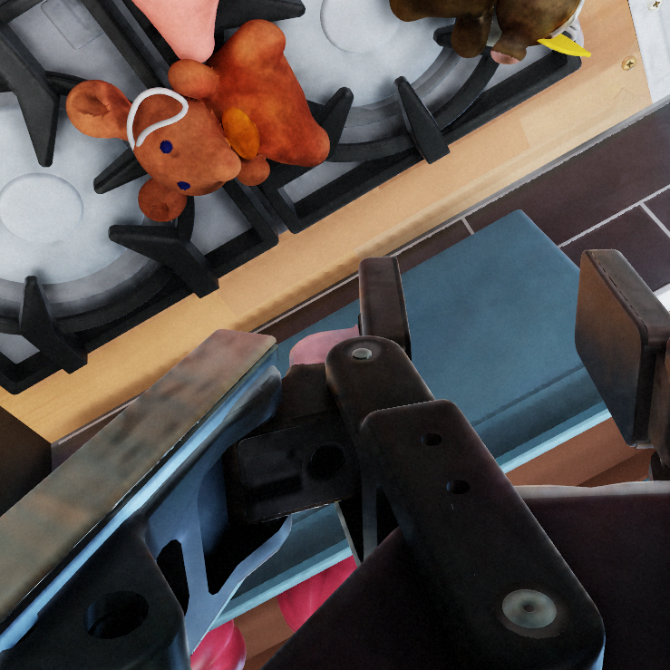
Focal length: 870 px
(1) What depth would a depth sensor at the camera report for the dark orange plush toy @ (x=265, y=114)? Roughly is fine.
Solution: About 28 centimetres.
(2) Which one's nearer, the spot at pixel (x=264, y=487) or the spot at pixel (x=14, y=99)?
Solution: The spot at pixel (x=264, y=487).
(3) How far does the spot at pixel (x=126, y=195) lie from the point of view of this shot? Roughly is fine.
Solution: About 34 centimetres.
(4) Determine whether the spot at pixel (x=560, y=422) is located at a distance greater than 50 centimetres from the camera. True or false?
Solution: False.
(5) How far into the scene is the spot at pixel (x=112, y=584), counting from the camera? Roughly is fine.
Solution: About 9 centimetres.
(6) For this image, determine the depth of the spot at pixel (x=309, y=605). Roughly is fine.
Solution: About 29 centimetres.
